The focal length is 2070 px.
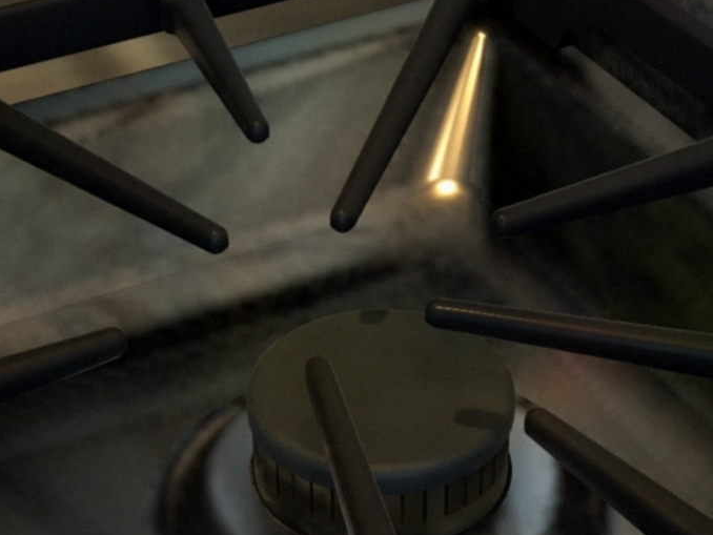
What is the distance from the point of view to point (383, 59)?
0.588 meters

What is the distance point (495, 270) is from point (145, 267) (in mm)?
96

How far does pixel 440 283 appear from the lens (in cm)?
56.8

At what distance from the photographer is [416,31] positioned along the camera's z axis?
59.4 centimetres

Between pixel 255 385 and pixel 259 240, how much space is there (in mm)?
115

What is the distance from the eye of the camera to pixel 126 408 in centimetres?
52.4

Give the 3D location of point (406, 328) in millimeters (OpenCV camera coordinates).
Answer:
(12, 14, 480)

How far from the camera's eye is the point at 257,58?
1.900ft

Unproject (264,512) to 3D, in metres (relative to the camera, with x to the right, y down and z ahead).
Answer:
(-0.021, 0.055, 0.465)

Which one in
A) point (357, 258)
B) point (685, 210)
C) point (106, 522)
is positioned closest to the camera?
point (106, 522)

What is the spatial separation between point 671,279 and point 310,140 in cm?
11.3

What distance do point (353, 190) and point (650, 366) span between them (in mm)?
83

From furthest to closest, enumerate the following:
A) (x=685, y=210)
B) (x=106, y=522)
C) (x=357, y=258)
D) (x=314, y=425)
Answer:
(x=357, y=258) → (x=685, y=210) → (x=106, y=522) → (x=314, y=425)

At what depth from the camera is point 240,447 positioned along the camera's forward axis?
0.484 metres

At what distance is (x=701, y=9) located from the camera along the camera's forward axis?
1.748ft

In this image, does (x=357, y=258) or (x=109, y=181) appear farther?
(x=357, y=258)

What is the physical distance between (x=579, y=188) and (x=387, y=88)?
0.134m

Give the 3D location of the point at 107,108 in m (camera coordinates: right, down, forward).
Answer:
(-0.067, -0.043, 0.558)

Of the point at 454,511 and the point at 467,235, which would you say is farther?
the point at 467,235

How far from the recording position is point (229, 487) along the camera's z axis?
18.59 inches

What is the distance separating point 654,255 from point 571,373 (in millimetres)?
37

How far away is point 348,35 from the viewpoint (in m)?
0.590

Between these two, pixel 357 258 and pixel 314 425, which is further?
pixel 357 258
